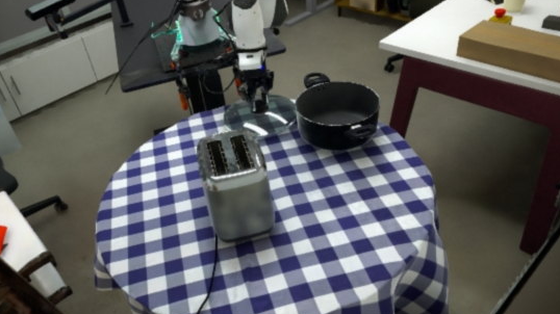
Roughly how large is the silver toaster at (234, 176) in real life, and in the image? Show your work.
True size ≈ 27.0 cm
Edge pixels: (224, 132), (248, 238)
Size in pixels = √((248 − 224)² + (238 − 132)²) = 109 px
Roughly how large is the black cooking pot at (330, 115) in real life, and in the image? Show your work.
True size ≈ 25.4 cm
Edge pixels: (295, 104), (377, 126)
Size in pixels = √((377 − 295)² + (126 − 104)²) = 85 px
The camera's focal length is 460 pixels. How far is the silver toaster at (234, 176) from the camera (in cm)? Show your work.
Distance = focal length × true size ÷ size in pixels = 460 × 27.0 ÷ 109 = 113.9 cm
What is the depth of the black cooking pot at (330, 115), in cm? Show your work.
Distance = focal length × true size ÷ size in pixels = 460 × 25.4 ÷ 85 = 137.5 cm
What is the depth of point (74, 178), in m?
2.654
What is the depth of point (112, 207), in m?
1.274
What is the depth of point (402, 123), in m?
1.999
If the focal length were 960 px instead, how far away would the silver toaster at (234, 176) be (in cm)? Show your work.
Distance = focal length × true size ÷ size in pixels = 960 × 27.0 ÷ 109 = 237.8 cm
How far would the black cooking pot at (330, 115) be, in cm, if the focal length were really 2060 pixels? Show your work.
Distance = focal length × true size ÷ size in pixels = 2060 × 25.4 ÷ 85 = 615.6 cm
